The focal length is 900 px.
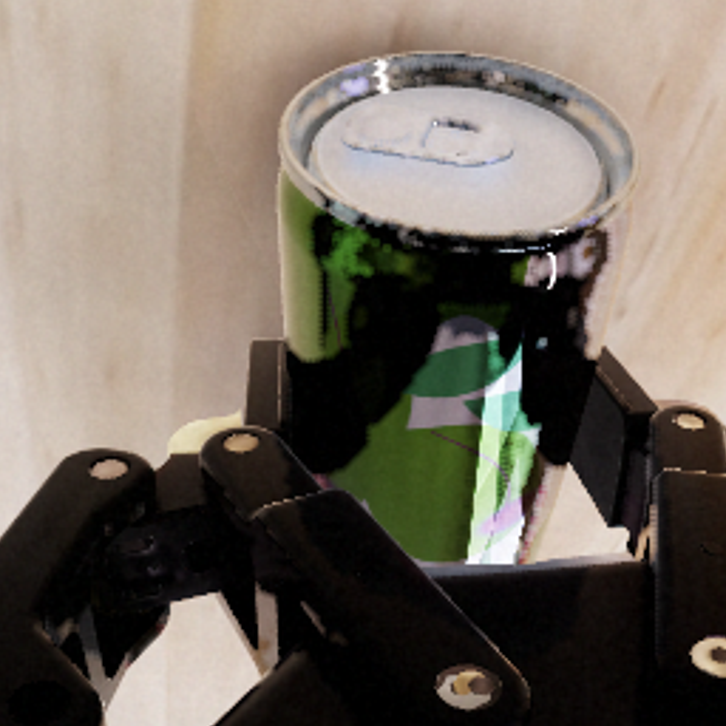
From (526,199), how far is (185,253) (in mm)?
80

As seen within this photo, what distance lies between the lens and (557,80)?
0.446 feet

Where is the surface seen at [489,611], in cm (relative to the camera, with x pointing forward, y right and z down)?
(9.5, 1.4, 2.7)

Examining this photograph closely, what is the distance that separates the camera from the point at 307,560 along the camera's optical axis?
9.3cm

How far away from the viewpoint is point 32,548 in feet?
0.323

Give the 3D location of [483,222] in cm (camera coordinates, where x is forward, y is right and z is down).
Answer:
(11.3, 1.5, -1.8)

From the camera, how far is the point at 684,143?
16.4 centimetres

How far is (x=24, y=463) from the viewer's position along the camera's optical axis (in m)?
0.216

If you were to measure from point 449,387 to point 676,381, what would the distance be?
0.113m

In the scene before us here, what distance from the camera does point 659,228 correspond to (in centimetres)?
17.9

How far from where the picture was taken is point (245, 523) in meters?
0.108

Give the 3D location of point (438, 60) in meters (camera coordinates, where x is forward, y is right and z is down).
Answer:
(0.141, 0.013, -0.049)

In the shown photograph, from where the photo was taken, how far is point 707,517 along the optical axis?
100mm

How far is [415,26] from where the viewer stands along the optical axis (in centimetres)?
14.4
